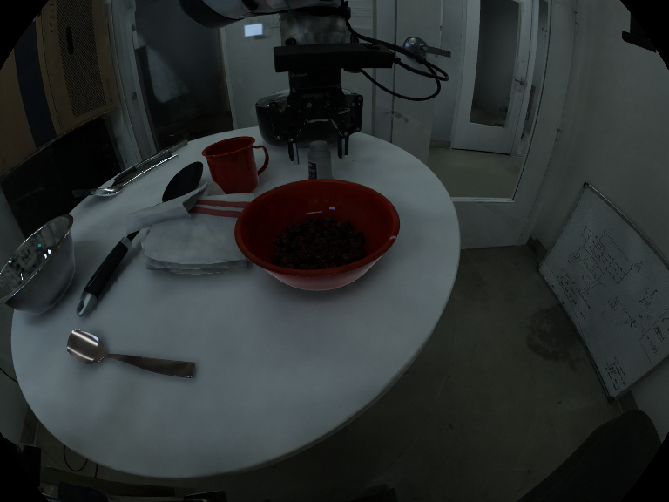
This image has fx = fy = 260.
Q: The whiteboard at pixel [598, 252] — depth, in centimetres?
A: 79.0
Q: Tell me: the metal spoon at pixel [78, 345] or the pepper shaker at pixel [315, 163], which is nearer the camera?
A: metal spoon
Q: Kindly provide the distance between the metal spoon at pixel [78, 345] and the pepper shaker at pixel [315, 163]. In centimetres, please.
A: 40.5
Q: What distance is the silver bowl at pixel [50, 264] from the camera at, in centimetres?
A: 19.7
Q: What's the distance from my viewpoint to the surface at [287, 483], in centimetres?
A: 58.1
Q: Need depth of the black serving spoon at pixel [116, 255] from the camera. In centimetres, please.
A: 26.7
